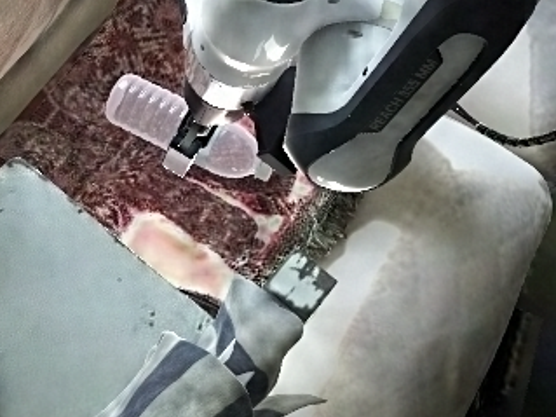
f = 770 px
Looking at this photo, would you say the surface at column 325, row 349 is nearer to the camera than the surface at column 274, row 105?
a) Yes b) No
b
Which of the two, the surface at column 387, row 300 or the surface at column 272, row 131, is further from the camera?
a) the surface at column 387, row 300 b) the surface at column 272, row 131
a
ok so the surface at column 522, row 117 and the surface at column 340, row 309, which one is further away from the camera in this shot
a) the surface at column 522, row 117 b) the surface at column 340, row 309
a
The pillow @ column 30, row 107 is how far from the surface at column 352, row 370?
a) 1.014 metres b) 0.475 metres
b
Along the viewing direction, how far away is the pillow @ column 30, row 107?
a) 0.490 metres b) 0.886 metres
b
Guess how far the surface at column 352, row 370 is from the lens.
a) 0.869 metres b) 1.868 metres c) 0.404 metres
a
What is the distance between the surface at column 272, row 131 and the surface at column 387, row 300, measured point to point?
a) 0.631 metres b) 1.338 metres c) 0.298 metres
c
